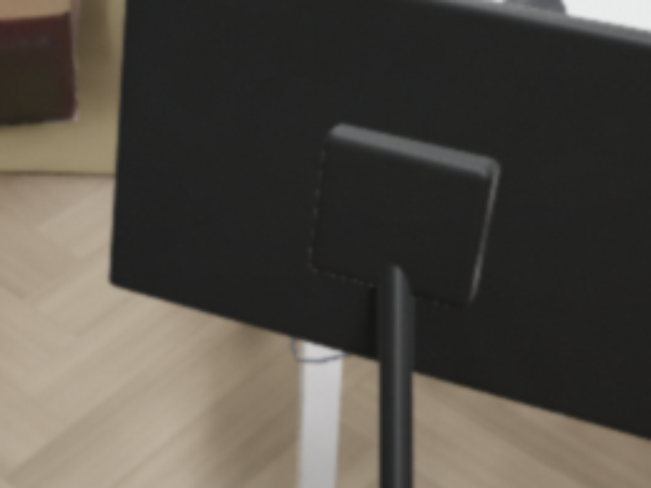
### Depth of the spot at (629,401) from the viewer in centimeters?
69.9 cm

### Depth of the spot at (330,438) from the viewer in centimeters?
140.8 cm

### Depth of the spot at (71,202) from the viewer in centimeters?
247.7 cm

